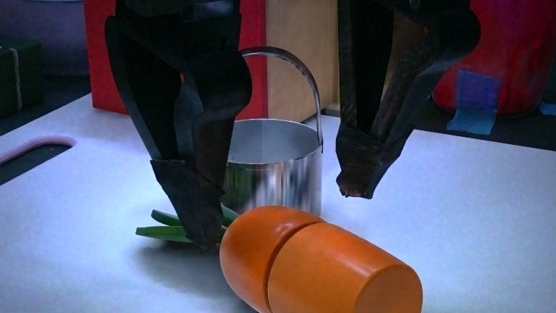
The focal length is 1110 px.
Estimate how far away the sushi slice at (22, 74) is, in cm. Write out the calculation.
Actual span ≈ 4.2 cm
Edge pixels: (20, 37), (24, 109)
Span in the image = √((24 - 20)² + (109 - 37)²) = 72 px
Depth = focal length × actual span / span in the image = 1110 × 4.2 / 72 = 64.8 cm
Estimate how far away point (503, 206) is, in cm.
50.2
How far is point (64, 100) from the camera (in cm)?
65.6
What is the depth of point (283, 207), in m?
0.401
